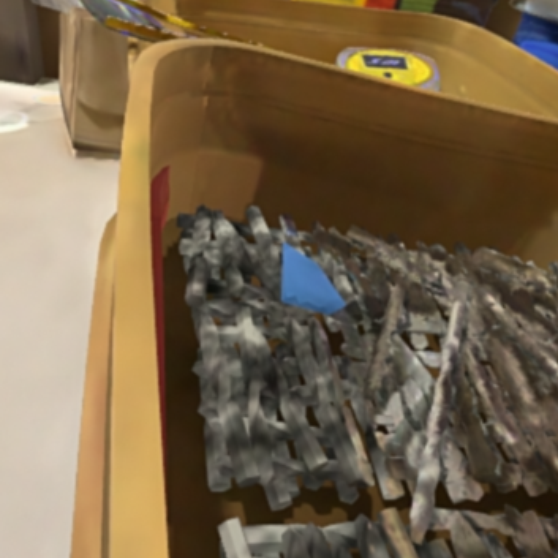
<question>So how far away from us is point <358, 155> in this picture? Roughly is fine. Write numbers in words.</question>
<answer>sixteen centimetres</answer>
<question>Which of point <465, 138> and point <470, 487> is at the front, depth-wise?</question>
<answer>point <470, 487></answer>
<question>what's the real distance point <271, 204> to point <470, 487>
Roughly is fine. Write numbers in words.</question>
<answer>ten centimetres</answer>
